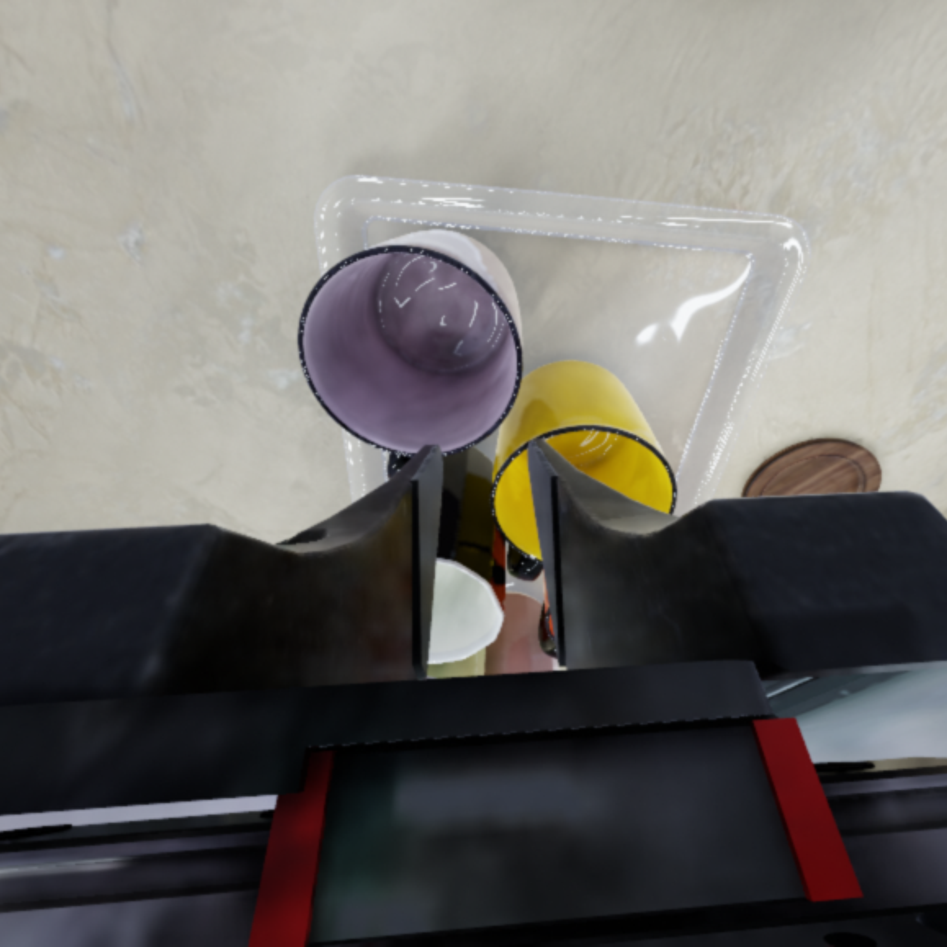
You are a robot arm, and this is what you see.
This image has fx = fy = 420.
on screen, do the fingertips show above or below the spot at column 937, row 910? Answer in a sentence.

The fingertips appear above the spot at column 937, row 910 in the picture.

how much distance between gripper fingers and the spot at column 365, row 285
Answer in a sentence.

The gap is 120 millimetres.

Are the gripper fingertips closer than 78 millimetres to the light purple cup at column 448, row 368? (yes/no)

No

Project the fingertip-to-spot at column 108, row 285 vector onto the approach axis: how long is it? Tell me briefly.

143 millimetres.

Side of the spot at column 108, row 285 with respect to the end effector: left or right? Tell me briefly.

Confirmed: left.

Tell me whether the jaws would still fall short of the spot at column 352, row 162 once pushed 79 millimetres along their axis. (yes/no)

Yes

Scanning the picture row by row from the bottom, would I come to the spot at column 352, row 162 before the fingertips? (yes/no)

No.

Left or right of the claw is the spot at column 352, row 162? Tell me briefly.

Left!

